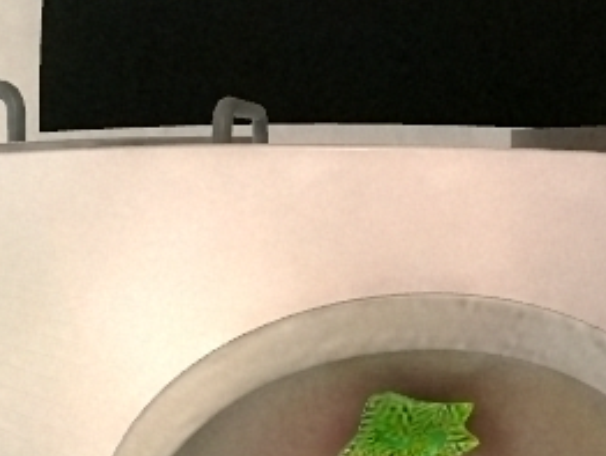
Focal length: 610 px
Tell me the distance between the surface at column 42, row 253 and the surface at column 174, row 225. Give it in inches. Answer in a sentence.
I'd say 1.2in.
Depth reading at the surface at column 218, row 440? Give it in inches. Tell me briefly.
Roughly 6.1in.
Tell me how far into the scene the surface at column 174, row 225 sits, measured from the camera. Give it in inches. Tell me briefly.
Depth: 4.7in.
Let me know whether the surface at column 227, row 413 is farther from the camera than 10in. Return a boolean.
false
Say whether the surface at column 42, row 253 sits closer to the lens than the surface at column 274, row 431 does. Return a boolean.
true
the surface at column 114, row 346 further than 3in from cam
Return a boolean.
true
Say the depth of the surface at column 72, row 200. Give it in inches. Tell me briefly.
About 4.8in from the camera.
